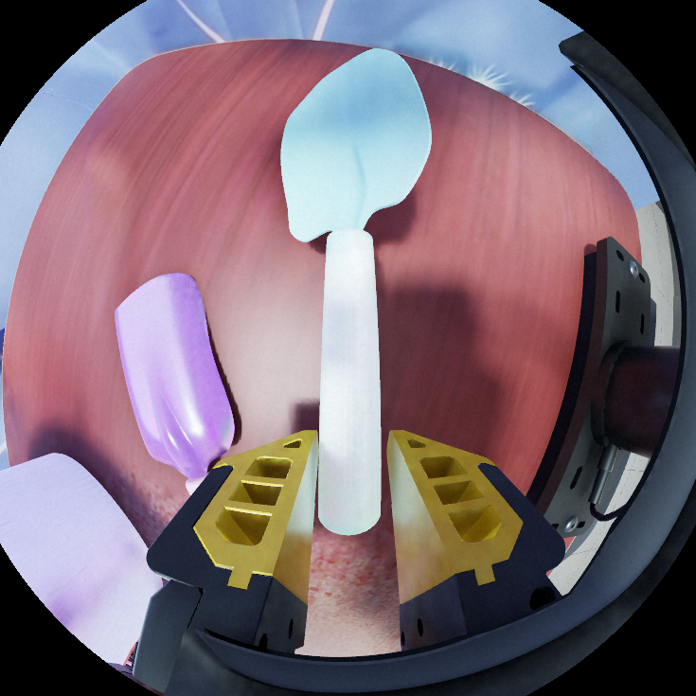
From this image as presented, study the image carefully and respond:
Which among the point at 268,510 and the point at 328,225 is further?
the point at 328,225

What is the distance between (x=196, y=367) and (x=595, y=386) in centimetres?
21.2

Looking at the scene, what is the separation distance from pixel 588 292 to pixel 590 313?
16 mm

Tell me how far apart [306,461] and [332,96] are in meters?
0.149

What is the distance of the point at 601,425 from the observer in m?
0.100

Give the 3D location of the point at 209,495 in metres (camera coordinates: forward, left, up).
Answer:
(0.052, 0.032, -0.035)

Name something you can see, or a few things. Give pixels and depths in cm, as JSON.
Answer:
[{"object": "pale blue utensil", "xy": [342, 134], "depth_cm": 8.9}, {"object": "purple pink scoop", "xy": [148, 321], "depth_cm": 11.5}]

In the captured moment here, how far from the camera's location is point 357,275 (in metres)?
0.079

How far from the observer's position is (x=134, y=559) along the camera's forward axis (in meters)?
0.106

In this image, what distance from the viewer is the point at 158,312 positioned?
11.6 cm

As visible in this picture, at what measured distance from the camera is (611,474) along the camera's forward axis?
11.0 centimetres

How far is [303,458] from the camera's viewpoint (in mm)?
73

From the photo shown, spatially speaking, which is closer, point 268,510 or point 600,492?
point 268,510

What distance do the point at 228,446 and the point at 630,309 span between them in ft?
0.838

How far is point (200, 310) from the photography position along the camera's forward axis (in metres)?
0.126

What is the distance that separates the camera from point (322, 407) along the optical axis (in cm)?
8.4

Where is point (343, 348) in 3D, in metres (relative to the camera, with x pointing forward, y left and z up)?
(0.079, 0.001, 0.000)

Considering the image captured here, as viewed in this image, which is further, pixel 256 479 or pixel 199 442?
pixel 199 442
